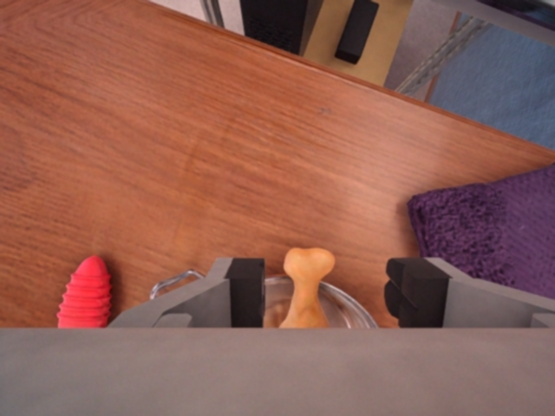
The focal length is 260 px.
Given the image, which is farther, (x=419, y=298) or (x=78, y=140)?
(x=78, y=140)

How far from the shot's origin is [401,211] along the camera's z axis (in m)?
0.156

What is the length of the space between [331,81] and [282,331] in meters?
0.159

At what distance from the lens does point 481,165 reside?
159mm

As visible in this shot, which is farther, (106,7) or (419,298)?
(106,7)

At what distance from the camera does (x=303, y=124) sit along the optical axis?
157 millimetres

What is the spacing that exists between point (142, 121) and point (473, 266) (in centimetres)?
20.0

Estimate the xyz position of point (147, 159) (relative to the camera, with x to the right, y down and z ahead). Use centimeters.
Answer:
(-7.6, -2.9, 15.4)

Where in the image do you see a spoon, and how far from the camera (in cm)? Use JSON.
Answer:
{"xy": [81, 306], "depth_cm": 13.5}

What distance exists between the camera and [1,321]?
0.148 meters

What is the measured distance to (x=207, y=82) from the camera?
15.7cm

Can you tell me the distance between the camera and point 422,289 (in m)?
0.067

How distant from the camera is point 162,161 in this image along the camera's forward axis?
0.154 m

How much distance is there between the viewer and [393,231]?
0.156 metres

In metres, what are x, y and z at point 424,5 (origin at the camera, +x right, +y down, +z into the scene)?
(0.459, -0.633, 0.825)

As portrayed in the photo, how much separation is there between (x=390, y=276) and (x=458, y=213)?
85 mm

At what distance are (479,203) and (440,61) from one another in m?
0.308
